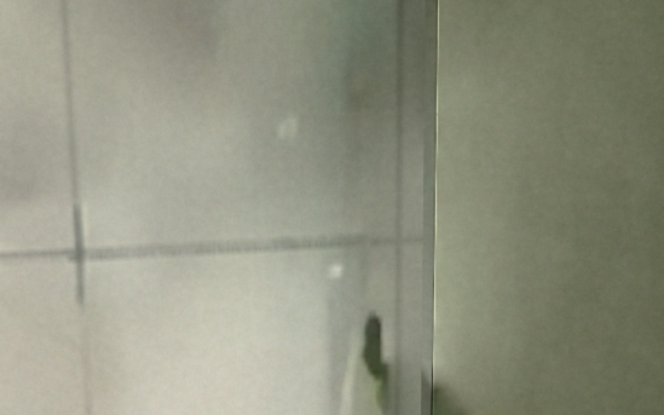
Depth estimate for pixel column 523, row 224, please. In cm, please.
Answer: Approximately 94.7 centimeters.
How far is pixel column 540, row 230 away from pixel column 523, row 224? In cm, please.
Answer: Approximately 1.5 centimeters.
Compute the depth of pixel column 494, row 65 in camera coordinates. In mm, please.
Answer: Approximately 910 millimeters.
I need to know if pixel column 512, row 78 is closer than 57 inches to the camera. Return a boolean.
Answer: True
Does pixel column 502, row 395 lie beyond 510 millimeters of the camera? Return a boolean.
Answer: True
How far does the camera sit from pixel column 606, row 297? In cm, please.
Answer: Approximately 97.5 centimeters.
